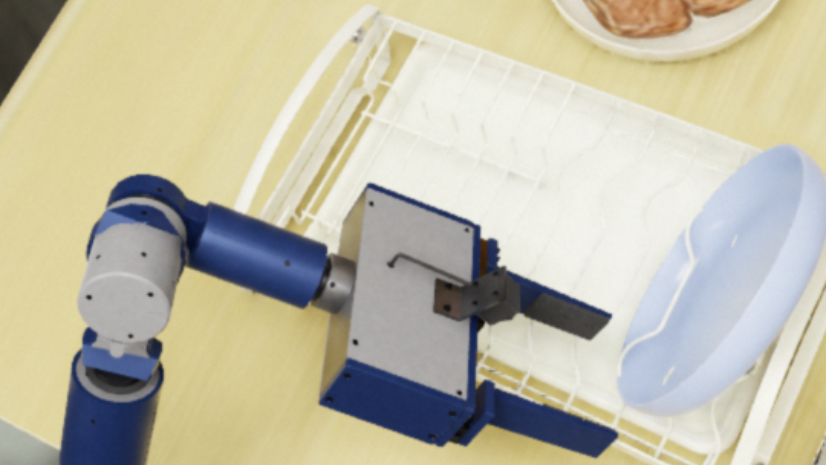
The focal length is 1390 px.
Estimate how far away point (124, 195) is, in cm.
83.5
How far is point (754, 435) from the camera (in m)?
0.91
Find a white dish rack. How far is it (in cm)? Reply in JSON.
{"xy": [325, 58], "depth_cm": 110.3}
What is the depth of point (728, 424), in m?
1.02
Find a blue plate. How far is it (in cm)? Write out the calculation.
Location: (771, 221)
Edges: (667, 417), (802, 150)
Apparent size = √((802 - 667)² + (417 - 150)²) = 299 px
Real size ≈ 21.2 cm
Depth = focal length · real size / apparent size = 1390 · 21.2 / 299 = 98.6 cm
